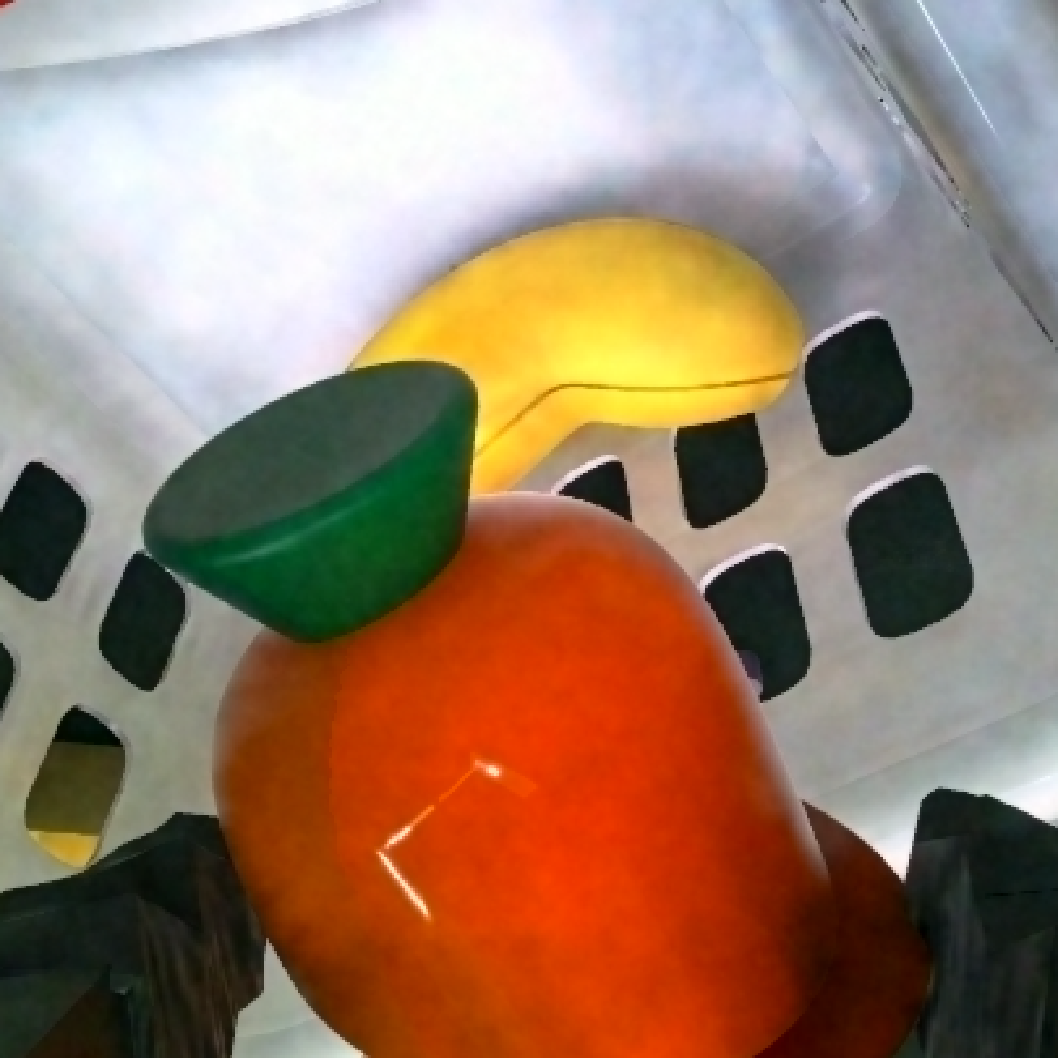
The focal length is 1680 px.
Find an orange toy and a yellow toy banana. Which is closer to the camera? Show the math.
Orange toy: at (589, 798), depth ≈ 9.4 cm
Yellow toy banana: at (549, 327), depth ≈ 25.9 cm
Compare the depths: 9.4 < 25.9
Closer: orange toy
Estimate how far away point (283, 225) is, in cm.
28.2
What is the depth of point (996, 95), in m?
0.15
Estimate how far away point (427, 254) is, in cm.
28.5
